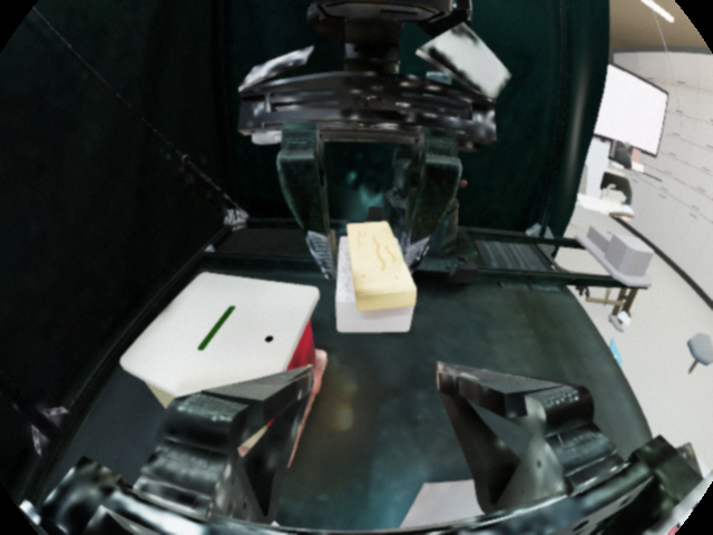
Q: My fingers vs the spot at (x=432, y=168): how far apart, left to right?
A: Right by 3.2 cm.
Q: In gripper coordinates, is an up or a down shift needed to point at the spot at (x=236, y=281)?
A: Down.
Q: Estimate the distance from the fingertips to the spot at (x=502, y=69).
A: 18.6 cm.
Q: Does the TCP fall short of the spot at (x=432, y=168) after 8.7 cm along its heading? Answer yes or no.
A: No.
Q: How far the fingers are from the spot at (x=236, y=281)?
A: 21.4 cm.
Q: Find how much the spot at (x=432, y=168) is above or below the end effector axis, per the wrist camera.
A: Up by 8.9 cm.
